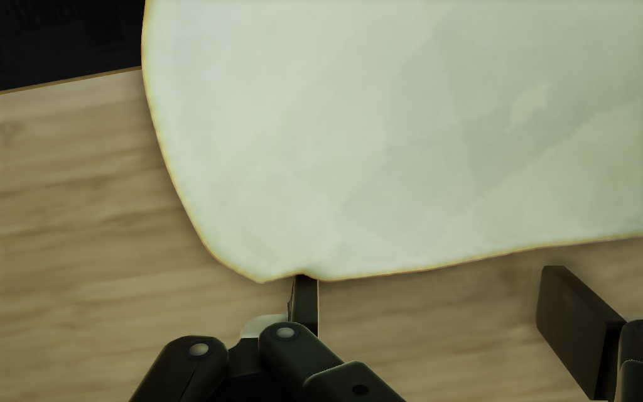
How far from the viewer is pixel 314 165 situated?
13.8 cm

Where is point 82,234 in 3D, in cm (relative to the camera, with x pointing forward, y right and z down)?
(16.5, -7.6, 1.1)

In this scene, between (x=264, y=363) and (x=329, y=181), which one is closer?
(x=264, y=363)

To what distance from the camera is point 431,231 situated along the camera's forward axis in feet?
0.469

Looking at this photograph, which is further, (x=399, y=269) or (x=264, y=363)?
(x=399, y=269)

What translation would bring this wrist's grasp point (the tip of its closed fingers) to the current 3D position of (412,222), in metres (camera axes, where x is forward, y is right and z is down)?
(-0.027, -0.008, -0.020)

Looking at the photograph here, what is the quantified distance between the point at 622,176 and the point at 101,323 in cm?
16.5

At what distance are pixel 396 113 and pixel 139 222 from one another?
3.43 inches

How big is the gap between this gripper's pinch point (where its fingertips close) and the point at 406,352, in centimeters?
2.8

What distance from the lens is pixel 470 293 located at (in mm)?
172

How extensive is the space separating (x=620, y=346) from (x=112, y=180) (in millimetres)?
142

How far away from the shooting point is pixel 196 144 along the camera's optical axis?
0.136 metres

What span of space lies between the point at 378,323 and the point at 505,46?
3.76 inches

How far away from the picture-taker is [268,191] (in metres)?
0.140

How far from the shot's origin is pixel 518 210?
14.2cm

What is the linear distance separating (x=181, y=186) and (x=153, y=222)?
0.101 feet

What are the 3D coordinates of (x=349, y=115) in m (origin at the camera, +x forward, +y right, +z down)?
(0.134, 0.007, -0.022)

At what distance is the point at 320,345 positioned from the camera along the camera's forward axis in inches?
4.36

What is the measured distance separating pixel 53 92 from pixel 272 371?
0.342ft

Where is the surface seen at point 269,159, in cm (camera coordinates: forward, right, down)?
(13.7, -1.4, -1.1)

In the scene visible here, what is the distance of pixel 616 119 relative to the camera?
135 mm

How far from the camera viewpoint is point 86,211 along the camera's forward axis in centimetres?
16.3

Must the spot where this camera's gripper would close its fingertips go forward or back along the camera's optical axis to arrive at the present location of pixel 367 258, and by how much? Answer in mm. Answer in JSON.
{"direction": "back", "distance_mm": 24}

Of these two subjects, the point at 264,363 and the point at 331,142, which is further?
the point at 331,142

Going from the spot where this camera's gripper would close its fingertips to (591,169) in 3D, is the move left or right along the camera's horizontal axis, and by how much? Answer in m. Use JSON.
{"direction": "right", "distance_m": 0.039}
